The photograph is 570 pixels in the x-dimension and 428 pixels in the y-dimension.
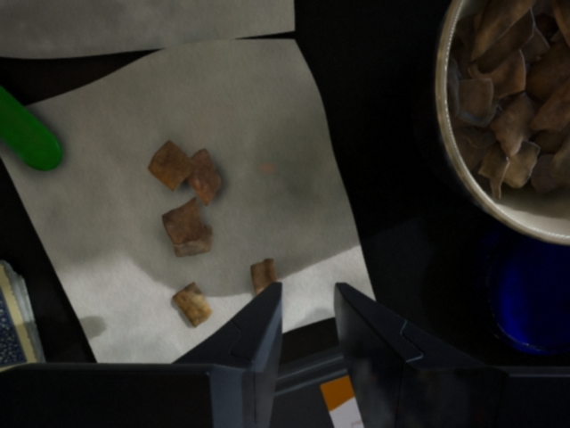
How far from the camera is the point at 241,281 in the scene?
6.35 inches

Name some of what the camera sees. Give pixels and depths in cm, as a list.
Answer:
- green spoon (36, 142): 14.2 cm

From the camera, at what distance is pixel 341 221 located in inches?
6.22

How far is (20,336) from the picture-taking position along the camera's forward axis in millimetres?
158

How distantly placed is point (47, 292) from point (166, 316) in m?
0.068

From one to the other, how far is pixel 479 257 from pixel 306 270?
0.315 feet

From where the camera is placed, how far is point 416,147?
15.7cm

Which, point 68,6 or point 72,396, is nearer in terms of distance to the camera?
point 72,396

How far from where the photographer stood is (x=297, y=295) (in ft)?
0.537

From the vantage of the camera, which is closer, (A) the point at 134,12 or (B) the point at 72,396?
(B) the point at 72,396

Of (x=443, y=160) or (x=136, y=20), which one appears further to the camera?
(x=136, y=20)

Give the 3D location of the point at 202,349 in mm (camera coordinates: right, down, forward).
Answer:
(-17, 28, 59)

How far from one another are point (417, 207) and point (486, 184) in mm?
36

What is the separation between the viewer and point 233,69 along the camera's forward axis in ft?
0.476

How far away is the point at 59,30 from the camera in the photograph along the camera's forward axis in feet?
0.465

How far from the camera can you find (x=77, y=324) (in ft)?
0.542

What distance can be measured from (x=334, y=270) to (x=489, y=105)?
10.3 centimetres

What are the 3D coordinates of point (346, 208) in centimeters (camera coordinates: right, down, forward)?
(3.4, -0.3, 15.7)
